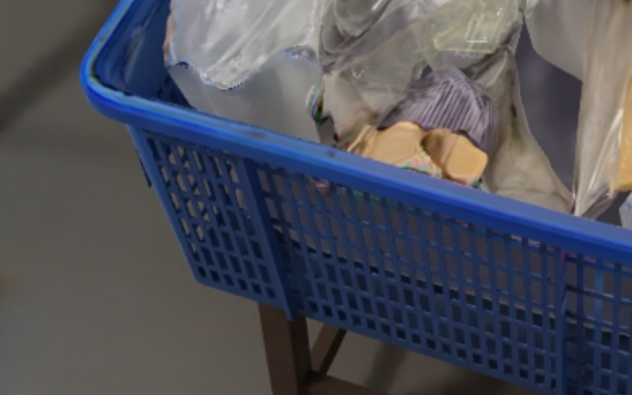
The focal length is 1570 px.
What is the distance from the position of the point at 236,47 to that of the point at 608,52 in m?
0.316

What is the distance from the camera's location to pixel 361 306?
149.3cm

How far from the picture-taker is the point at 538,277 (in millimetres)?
1304

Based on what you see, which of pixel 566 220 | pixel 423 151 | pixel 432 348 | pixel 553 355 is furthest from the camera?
pixel 432 348

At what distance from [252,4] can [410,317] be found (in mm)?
373

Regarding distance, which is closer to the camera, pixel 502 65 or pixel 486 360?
pixel 502 65

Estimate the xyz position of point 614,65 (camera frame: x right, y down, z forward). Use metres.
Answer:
(0.251, -0.111, 1.307)

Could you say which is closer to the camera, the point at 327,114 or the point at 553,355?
the point at 327,114

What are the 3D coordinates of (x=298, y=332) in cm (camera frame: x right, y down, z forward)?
(-2.0, 15.1, 177.1)

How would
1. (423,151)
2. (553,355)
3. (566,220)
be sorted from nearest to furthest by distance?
(566,220)
(423,151)
(553,355)

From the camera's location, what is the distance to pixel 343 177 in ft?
4.138

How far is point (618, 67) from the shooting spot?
4.291ft

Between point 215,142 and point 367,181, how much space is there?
0.452ft

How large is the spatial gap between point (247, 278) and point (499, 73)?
0.351m

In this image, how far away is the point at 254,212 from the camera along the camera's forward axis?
4.574 feet

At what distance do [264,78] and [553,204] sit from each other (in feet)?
0.872

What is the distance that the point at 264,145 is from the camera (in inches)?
50.30

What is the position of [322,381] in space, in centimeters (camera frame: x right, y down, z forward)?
(0.8, 21.5, 184.7)

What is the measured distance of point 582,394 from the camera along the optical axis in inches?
57.16

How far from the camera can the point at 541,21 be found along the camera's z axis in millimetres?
1357

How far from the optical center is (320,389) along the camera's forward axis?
6.043 ft

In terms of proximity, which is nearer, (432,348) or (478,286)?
(478,286)

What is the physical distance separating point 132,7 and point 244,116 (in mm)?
142
